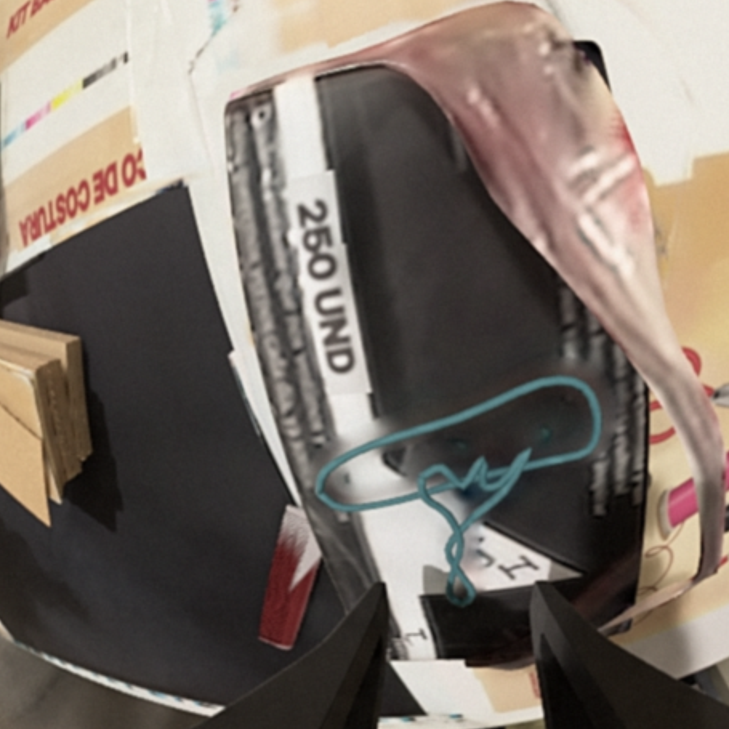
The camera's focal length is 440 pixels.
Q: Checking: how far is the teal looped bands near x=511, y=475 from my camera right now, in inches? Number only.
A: 4.5
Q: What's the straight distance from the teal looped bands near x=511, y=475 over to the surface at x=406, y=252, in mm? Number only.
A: 66
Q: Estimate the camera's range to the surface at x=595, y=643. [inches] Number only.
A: 2.6
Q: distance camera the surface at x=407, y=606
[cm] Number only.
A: 14.8
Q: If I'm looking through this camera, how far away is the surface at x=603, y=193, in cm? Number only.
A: 7.0
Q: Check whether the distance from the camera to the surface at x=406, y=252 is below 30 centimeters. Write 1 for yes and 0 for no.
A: 1
